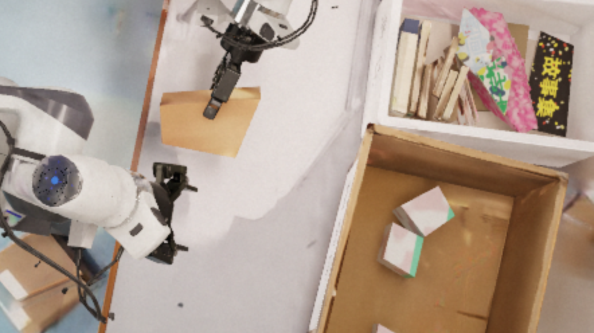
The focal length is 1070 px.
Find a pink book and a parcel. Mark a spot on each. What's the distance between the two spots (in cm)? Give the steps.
Pink book: at (522, 96), depth ≈ 191.4 cm
Parcel: at (183, 113), depth ≈ 186.8 cm
Difference in the image plane ≈ 61.0 cm
Depth difference = 191.4 - 186.8 = 4.6 cm
Total distance = √(difference in the image plane² + depth difference²) = √(61.0² + 4.6²) = 61.2 cm
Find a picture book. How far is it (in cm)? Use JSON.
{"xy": [479, 50], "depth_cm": 192.3}
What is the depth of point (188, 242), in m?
2.059
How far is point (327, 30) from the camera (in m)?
2.094
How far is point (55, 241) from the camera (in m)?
2.732
